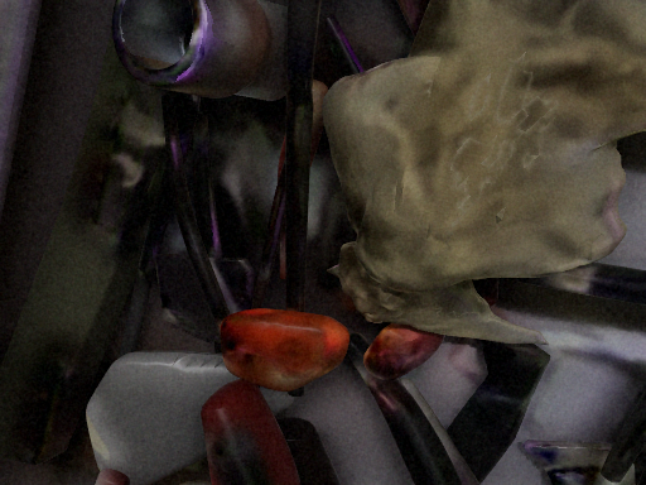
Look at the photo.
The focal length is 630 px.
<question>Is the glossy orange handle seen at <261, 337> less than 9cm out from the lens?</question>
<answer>nope</answer>
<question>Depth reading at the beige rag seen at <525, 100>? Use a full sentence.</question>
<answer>From the lens, the beige rag seen at <525, 100> is about 10.4cm away.</answer>
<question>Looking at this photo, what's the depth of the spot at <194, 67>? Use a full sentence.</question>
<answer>Seen from the camera, the spot at <194, 67> lies at a depth of 9.9cm.</answer>
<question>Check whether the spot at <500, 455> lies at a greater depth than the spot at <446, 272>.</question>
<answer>yep</answer>
